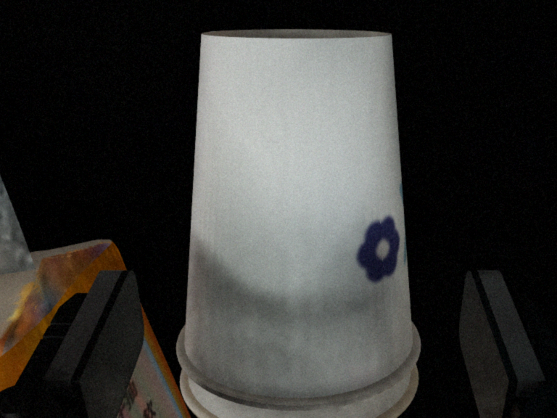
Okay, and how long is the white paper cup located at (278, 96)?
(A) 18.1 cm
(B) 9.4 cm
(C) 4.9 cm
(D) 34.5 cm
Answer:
B
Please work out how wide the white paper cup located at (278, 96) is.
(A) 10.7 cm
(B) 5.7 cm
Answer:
B
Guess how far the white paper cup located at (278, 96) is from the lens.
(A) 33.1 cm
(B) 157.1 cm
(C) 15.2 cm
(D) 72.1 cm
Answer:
C
